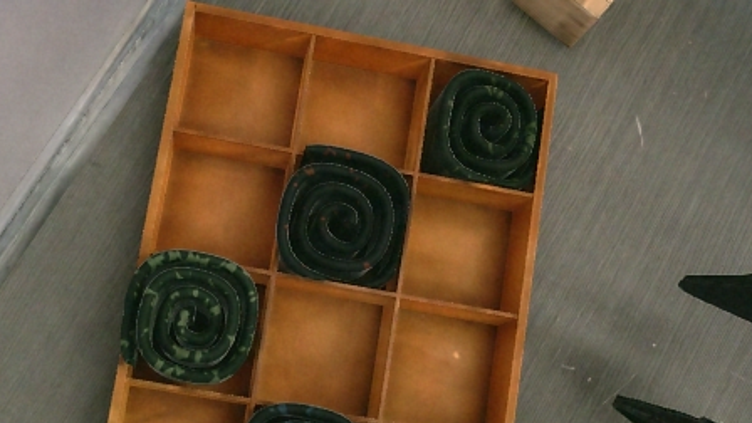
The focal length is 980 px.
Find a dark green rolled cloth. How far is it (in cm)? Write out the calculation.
Location: (511, 136)
Opposite edges: (472, 182), (493, 72)
Size in pixels = √((493 − 472)² + (182 − 72)²) = 112 px
Physical size ≈ 7.9 cm
Distance = focal length × physical size / size in pixels = 980 × 7.9 / 112 = 69.1 cm
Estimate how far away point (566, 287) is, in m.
0.714
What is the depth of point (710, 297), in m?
0.617
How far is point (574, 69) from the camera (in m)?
0.737
